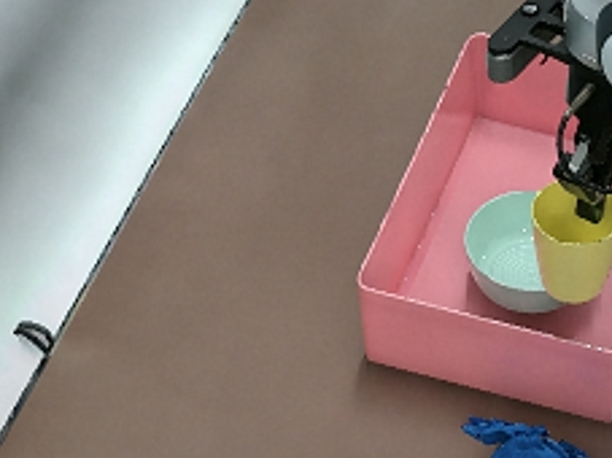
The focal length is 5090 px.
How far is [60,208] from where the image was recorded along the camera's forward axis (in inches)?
178.99

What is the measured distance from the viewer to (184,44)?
4683 millimetres

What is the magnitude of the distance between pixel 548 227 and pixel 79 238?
479mm

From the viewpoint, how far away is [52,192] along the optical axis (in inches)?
179.51

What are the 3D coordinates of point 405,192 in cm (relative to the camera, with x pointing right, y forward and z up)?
(8.7, 441.9, 3.2)

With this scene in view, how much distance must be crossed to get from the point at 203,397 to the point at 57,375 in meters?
0.128

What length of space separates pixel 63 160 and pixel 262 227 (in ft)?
0.669

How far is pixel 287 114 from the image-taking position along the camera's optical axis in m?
4.606

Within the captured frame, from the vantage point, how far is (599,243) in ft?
13.765

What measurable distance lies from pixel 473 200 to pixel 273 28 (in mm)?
281

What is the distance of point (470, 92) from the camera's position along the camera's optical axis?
14.962 feet

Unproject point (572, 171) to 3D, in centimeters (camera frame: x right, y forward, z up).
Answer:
(21.8, 415.6, 4.7)

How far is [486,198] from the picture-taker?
14.861 feet

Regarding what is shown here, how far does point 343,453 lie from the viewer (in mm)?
4337
